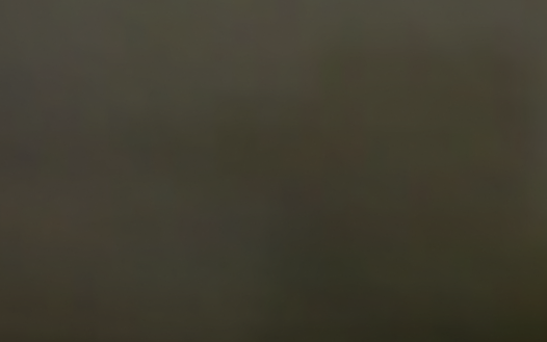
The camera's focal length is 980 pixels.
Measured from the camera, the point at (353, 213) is 9.1 centimetres away.
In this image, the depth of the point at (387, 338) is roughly 9.1 centimetres.
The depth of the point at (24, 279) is 9.5 centimetres.
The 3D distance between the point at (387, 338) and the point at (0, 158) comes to 3.9 centimetres.
